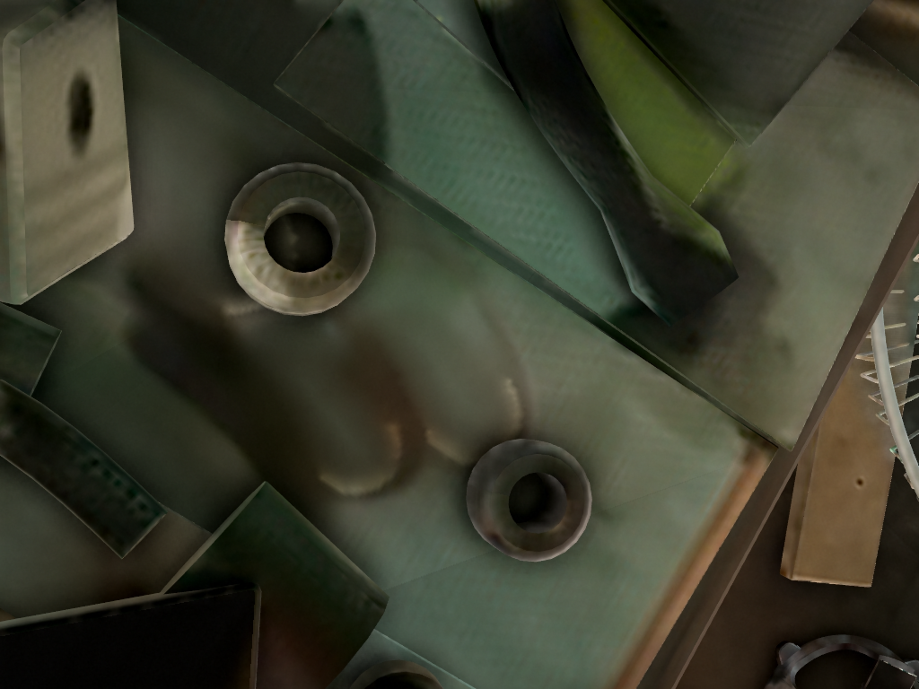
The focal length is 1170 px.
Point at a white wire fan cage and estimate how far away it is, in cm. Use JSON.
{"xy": [905, 452], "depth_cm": 49.6}
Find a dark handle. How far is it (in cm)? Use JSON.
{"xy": [674, 261], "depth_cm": 20.6}
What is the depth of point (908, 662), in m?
0.580
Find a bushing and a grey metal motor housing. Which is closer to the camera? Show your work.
Bushing: pixel (336, 211), depth ≈ 18.5 cm
Grey metal motor housing: pixel (788, 651), depth ≈ 57.3 cm
Compare the depths: 18.5 < 57.3
Closer to the camera: bushing
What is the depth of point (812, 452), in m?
0.544
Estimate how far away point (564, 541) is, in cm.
19.3
